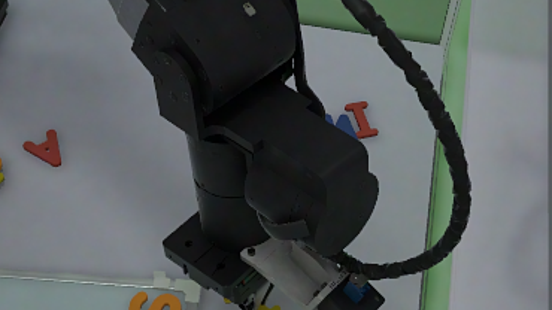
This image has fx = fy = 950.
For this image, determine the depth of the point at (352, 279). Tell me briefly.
Roughly 59.4cm from the viewpoint.
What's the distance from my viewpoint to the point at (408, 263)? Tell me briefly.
About 57.5cm.
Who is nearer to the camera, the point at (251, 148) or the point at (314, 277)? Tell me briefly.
It's the point at (251, 148).
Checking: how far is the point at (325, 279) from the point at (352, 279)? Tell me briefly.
roughly 3.1cm
